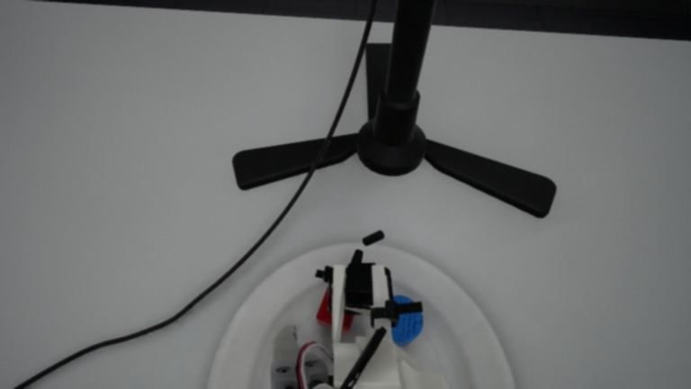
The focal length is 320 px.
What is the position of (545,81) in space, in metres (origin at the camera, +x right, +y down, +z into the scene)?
(0.210, -0.118, 0.338)

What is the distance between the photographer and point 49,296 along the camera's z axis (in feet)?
0.71

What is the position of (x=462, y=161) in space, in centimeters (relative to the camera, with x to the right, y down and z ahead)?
(9.8, -2.7, 26.9)

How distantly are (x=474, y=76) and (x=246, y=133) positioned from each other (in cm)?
24.3

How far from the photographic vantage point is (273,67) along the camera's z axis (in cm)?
34.9

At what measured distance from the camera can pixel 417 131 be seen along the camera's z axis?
27.5cm

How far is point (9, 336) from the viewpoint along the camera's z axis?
20.3 cm

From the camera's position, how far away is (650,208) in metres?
0.25

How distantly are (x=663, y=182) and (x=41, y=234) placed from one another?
49.5cm

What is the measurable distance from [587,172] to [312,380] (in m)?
0.28

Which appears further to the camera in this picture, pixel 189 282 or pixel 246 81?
pixel 246 81

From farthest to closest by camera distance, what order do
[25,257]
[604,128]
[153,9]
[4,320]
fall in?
[153,9] → [604,128] → [25,257] → [4,320]

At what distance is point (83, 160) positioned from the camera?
0.28 metres

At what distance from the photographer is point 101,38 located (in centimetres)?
37.9

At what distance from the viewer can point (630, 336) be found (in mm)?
203

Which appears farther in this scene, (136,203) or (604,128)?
(604,128)

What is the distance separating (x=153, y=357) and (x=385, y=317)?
0.16 metres

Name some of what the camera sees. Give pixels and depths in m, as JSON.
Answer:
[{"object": "black cable", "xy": [371, 13], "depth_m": 0.165}]
